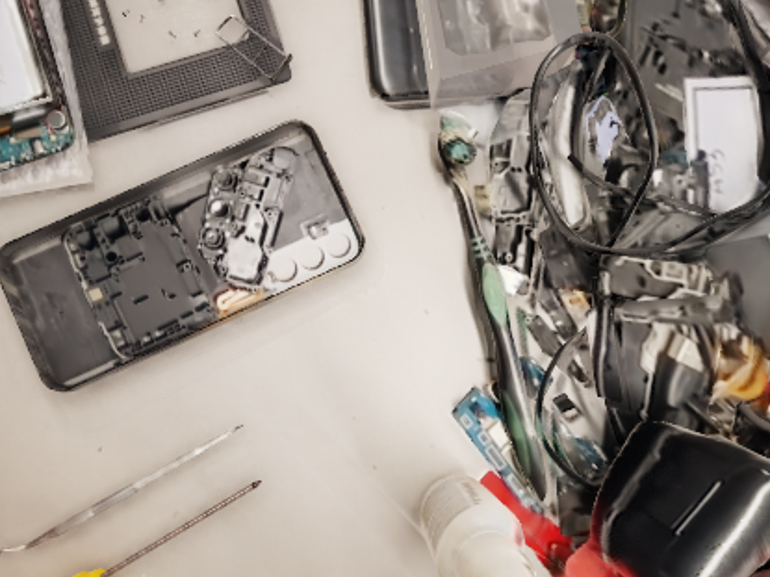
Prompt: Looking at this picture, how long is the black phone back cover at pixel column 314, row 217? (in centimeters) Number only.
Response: 17.4

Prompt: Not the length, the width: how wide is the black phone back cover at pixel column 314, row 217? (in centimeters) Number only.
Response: 8.1

